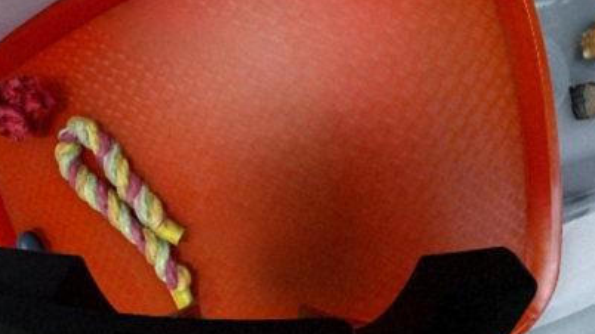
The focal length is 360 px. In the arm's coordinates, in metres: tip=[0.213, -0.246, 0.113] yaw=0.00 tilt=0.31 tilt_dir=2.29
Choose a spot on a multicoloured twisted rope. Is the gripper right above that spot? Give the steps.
Multicoloured twisted rope: pixel (117, 167)
Spot straight below the gripper: (269, 253)
Offset right in the picture: about -0.091 m
Offset up in the picture: about 0.051 m
Picture right, in the arm's axes = (cos(yaw), sin(yaw)) = (cos(0.00), sin(0.00)) = (1.000, 0.000)
Picture up, in the arm's axes = (-sin(yaw), cos(yaw)) = (0.000, 1.000)
Move = offset right * picture right + offset up * picture up = -0.091 * (1.000, 0.000) + 0.051 * (0.000, 1.000) = (-0.091, 0.051) m
Goal = tip + move = (0.213, -0.246) + (-0.091, 0.051) = (0.122, -0.195) m
Distance to move = sqrt((-0.091)^2 + 0.051^2) = 0.104 m
Lined up (within 0.02 m)? 0.104 >= 0.02, so no
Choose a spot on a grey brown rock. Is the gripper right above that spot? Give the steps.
Grey brown rock: pixel (580, 98)
Spot straight below the gripper: (269, 253)
Offset right in the picture: about 0.231 m
Offset up in the picture: about 0.105 m
Picture right, in the arm's axes = (cos(yaw), sin(yaw)) = (cos(0.00), sin(0.00)) = (1.000, 0.000)
Picture up, in the arm's axes = (-sin(yaw), cos(yaw)) = (0.000, 1.000)
Move = offset right * picture right + offset up * picture up = 0.231 * (1.000, 0.000) + 0.105 * (0.000, 1.000) = (0.231, 0.105) m
Goal = tip + move = (0.213, -0.246) + (0.231, 0.105) = (0.444, -0.141) m
Distance to move = sqrt(0.231^2 + 0.105^2) = 0.254 m
Lined up (within 0.02 m)? 0.254 >= 0.02, so no
